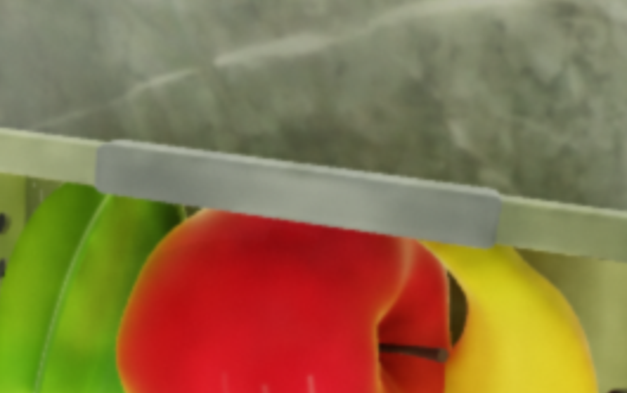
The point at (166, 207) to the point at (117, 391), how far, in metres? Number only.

0.052

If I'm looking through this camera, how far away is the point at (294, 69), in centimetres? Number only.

21.3

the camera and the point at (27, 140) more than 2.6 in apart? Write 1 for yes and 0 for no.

1

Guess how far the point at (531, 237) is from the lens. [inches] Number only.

5.0

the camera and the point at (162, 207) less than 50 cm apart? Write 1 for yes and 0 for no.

1

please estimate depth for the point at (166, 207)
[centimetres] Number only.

19.2

